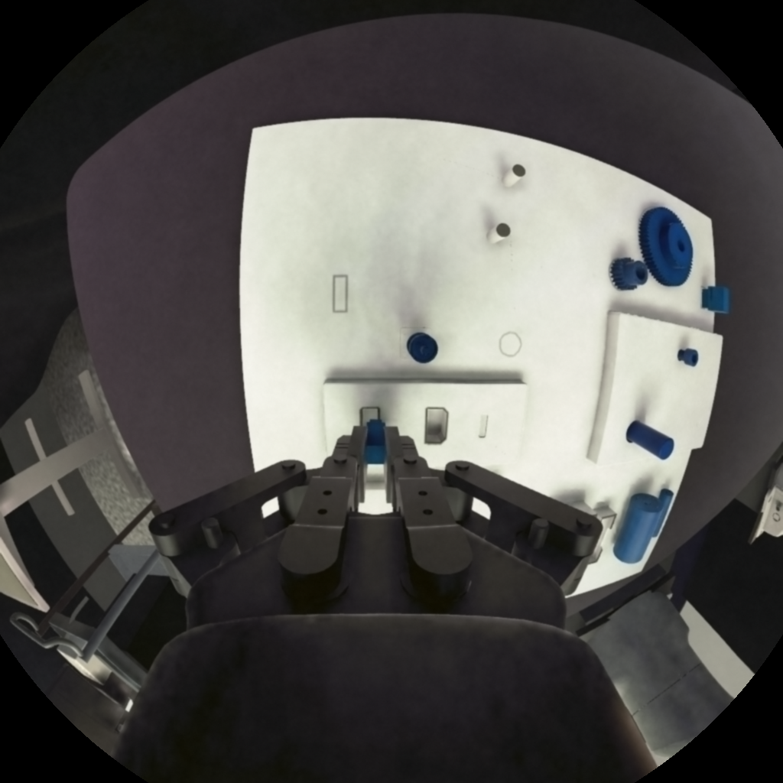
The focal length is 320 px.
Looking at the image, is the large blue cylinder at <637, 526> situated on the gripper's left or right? Right, as far as I can tell.
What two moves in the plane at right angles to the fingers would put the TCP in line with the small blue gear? Go 0.16 m to the right and 0.10 m up.
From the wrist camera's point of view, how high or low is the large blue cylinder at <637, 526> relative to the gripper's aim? Around 0.09 m down, I think.
